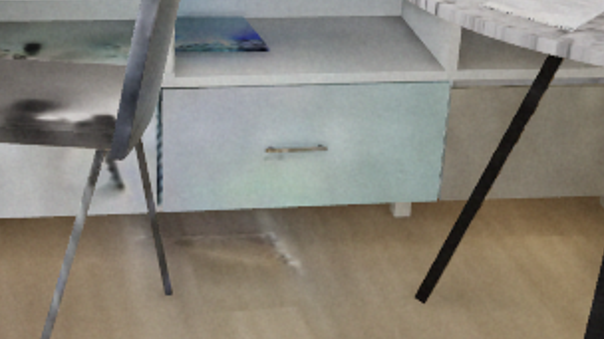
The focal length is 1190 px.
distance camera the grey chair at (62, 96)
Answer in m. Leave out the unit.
2.02
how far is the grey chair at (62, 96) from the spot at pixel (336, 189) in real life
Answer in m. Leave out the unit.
0.74
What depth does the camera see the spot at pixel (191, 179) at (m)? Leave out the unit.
2.48
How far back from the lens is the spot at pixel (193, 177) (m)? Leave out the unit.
2.48
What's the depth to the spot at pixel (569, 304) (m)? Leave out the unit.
2.44
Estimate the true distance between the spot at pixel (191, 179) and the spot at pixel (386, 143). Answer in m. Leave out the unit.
0.42
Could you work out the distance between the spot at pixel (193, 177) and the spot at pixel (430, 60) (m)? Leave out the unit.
0.56
